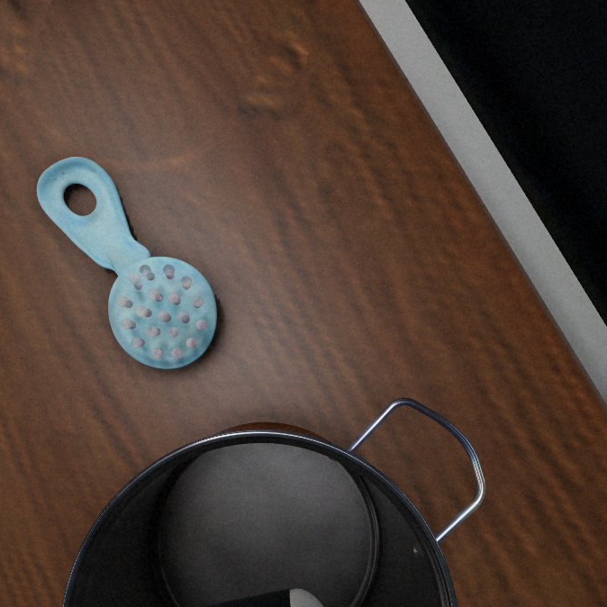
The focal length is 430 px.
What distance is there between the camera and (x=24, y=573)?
0.488 feet

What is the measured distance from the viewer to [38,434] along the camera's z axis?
6.31 inches

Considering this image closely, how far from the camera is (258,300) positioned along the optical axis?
17.9 centimetres

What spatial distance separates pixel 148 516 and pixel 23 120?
17.5cm

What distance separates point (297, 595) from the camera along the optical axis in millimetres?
83

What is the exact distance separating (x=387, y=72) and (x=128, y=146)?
11.8 centimetres

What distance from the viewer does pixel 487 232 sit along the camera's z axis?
7.55 inches

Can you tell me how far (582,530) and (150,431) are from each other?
178 millimetres

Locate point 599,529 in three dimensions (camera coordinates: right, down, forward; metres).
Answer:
(0.118, 0.091, 0.169)

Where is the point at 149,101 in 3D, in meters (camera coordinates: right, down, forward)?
(-0.068, -0.087, 0.194)

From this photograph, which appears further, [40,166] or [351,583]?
[40,166]

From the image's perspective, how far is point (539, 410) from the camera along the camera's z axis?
0.582 feet

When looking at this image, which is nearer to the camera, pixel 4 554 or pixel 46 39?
pixel 4 554

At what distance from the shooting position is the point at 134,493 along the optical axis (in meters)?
0.099

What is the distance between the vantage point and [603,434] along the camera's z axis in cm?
17.7

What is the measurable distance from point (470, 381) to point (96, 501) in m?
0.159
